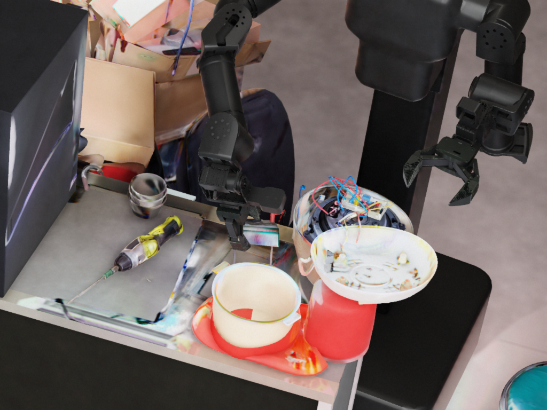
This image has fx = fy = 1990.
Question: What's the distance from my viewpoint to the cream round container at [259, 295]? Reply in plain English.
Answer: 4.40 m.

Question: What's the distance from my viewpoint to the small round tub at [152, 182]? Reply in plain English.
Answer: 4.61 m.

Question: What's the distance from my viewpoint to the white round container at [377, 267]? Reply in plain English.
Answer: 4.31 m.

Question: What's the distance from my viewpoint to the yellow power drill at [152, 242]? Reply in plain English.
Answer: 4.46 m.

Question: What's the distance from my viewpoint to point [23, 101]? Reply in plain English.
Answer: 4.06 m.

